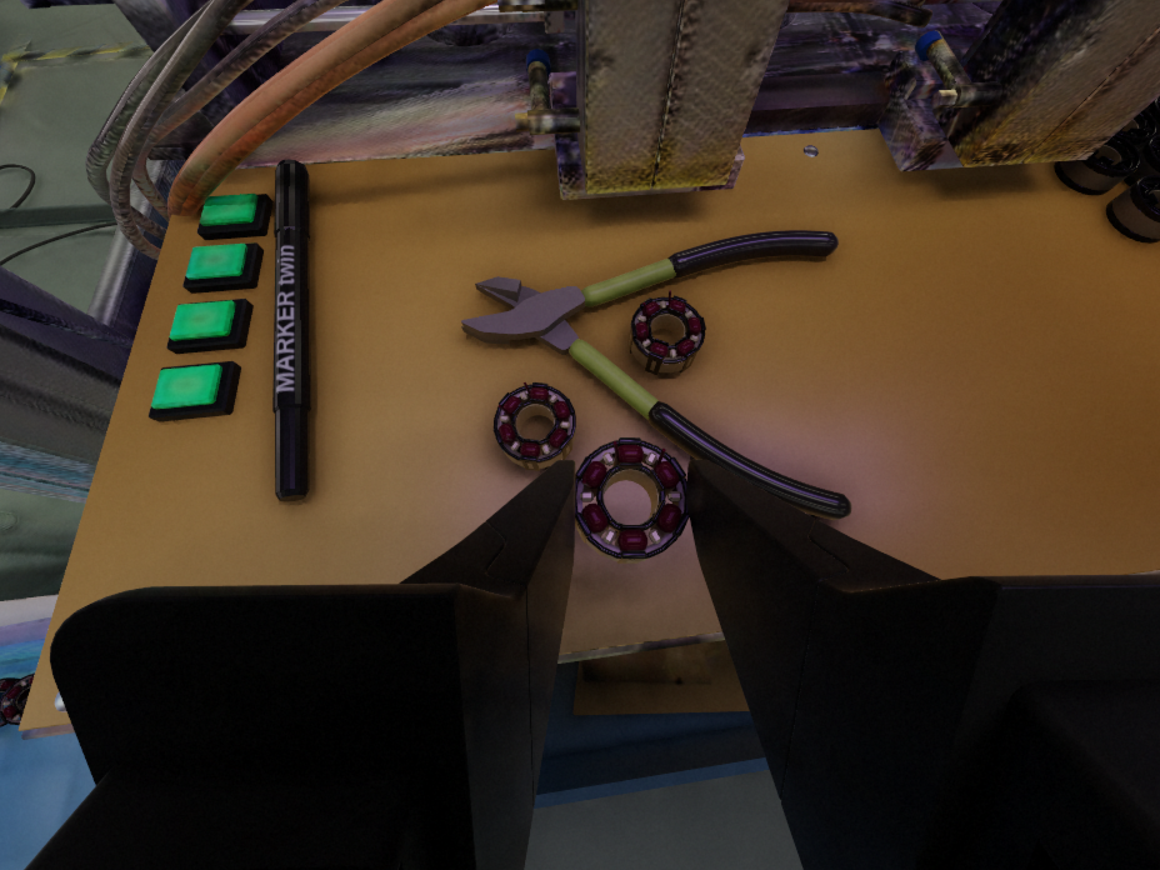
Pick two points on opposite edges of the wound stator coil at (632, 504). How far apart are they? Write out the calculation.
Physical span: about 2.7 cm
Edge pixels: (632, 437), (632, 563)
Apparent span = 563 - 437 = 126 px
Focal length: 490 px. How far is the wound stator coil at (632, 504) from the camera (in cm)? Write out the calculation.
Depth = focal length * physical span / apparent span = 490 * 2.7 / 126 = 10.5 cm
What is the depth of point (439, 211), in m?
0.211
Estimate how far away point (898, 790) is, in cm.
4.7
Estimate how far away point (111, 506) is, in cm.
15.8
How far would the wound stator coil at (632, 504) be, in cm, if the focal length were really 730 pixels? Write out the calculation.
Depth = focal length * physical span / apparent span = 730 * 2.7 / 126 = 15.6 cm
